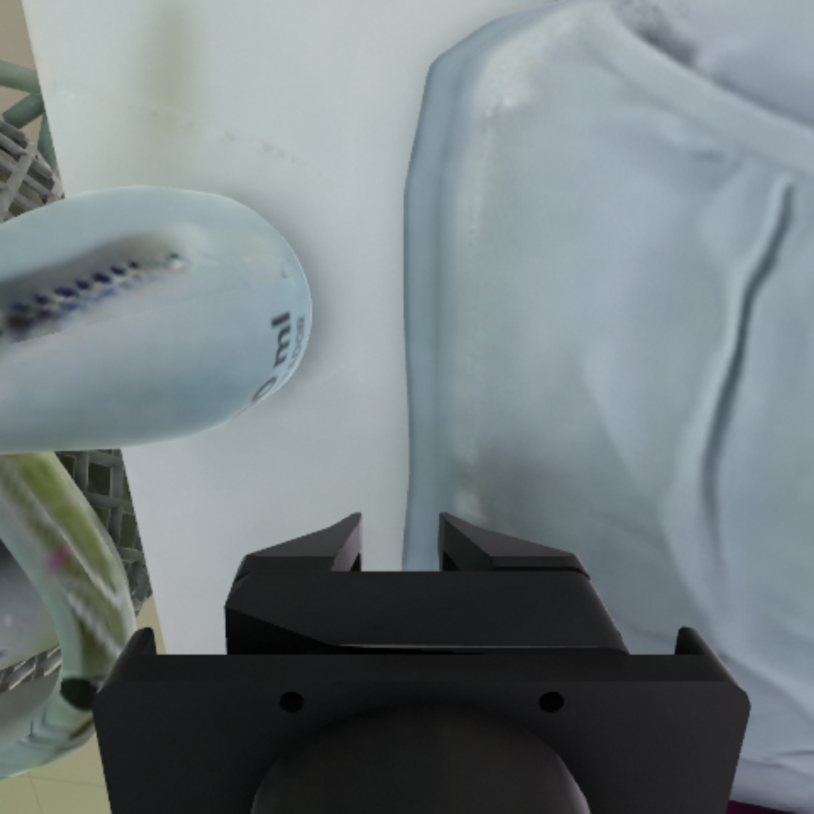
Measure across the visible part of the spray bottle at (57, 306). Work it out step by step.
True size ≈ 5.9 cm
Edge pixels: (40, 207), (84, 450)
Size in pixels = √((84 − 40)² + (450 − 207)²) = 247 px
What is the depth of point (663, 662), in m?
0.096
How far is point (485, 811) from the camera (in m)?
0.078
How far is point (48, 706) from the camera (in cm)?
41.4
